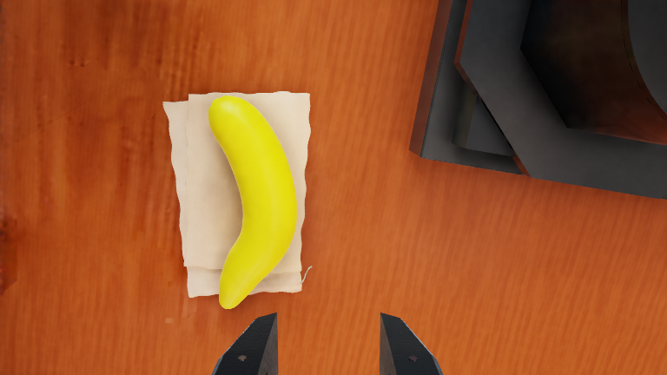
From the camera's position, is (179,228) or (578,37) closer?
(578,37)

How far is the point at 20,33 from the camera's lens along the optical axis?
252 mm

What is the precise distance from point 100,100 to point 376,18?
0.16 meters

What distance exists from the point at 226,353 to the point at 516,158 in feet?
0.51

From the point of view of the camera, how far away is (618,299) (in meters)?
0.29

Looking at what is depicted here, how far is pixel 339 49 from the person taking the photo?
25.9 cm

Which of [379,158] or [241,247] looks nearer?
[241,247]

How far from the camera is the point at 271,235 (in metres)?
0.24

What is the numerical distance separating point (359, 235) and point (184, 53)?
14.5cm

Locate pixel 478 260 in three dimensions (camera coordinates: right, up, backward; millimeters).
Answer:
(90, -45, -286)

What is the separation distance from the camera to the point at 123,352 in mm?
291

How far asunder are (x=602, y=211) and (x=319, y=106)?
0.18 metres

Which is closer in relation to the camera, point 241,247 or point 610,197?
point 241,247

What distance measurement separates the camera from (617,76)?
0.503 feet

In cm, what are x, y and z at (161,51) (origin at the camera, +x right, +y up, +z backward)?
(-9.5, 7.5, -25.6)

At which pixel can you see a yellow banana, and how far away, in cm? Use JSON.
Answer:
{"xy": [254, 242], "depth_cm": 24.5}

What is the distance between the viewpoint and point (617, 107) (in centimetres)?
16.6

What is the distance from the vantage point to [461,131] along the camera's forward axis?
8.80 inches
